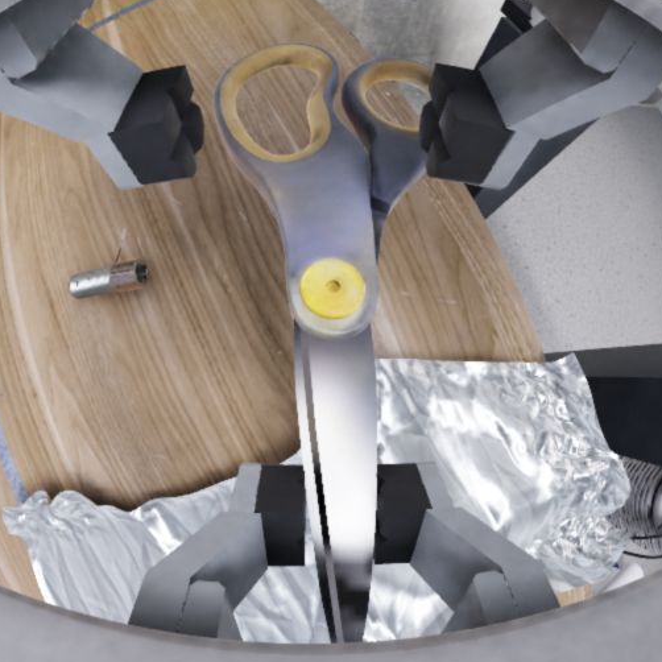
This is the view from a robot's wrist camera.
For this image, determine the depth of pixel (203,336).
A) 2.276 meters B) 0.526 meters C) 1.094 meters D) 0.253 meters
D) 0.253 meters
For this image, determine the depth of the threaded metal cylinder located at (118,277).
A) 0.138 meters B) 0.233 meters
B) 0.233 meters
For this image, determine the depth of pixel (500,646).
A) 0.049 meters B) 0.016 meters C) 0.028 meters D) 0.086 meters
C) 0.028 meters
